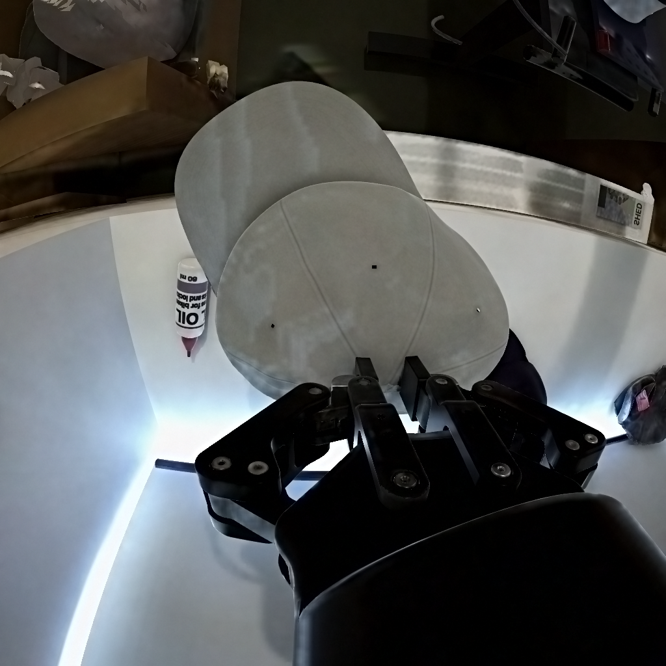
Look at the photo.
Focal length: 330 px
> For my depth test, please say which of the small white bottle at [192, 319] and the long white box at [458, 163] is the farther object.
The long white box
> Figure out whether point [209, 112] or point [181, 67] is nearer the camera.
Point [181, 67]
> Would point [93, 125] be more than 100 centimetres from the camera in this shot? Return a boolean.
False
